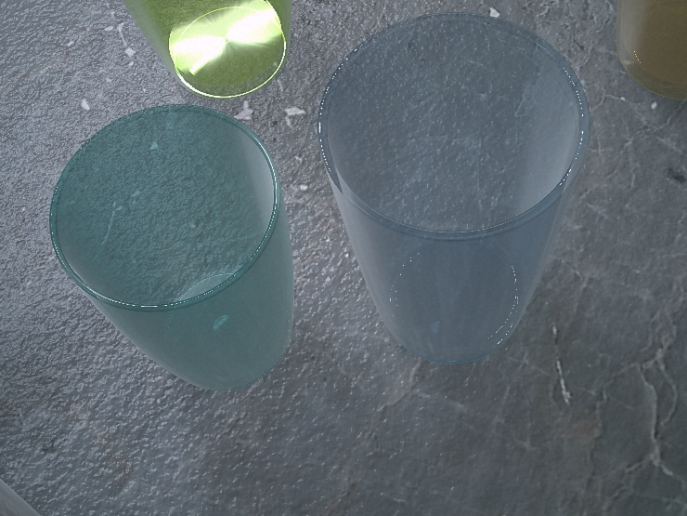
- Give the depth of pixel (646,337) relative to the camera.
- 43.2 centimeters
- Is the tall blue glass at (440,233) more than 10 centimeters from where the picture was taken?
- yep
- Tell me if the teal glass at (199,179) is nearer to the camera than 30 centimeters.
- nope
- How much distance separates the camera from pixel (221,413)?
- 43.5 centimeters
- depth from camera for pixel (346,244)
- 46.4 centimeters
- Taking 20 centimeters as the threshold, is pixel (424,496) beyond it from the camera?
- yep
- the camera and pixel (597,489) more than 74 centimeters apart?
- nope
